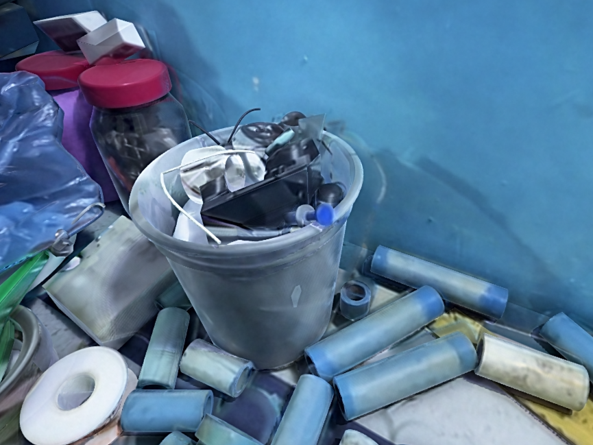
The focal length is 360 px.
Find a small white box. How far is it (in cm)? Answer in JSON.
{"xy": [113, 42], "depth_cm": 29.6}
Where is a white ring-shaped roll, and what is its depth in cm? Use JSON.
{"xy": [83, 424], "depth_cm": 19.3}
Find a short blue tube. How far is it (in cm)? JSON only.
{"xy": [171, 412], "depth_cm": 20.2}
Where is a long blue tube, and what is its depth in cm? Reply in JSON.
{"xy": [308, 395], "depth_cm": 20.6}
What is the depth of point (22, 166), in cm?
24.5
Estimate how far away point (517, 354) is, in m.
0.220
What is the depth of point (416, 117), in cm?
23.5
